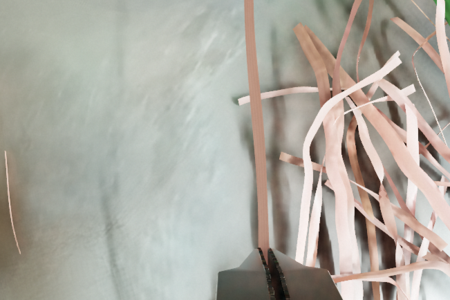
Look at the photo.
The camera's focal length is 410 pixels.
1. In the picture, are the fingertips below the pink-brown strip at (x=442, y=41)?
Yes.
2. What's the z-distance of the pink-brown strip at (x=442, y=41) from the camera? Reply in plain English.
The depth is 189 millimeters.
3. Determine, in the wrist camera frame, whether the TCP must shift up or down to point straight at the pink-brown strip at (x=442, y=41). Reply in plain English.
Direction: up.
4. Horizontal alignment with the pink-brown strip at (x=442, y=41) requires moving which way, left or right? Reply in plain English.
For the pink-brown strip at (x=442, y=41), it's right.
